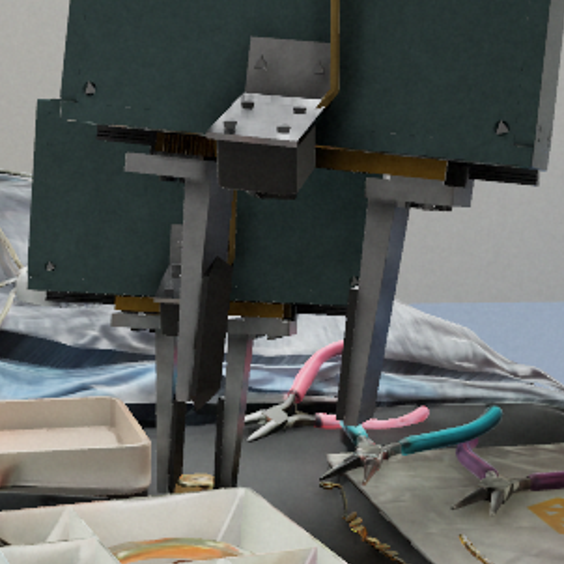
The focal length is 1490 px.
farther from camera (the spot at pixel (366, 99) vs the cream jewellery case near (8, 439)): cream jewellery case near (8, 439)
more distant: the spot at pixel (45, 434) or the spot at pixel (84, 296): spot at pixel (45, 434)
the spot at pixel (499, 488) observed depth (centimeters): 70
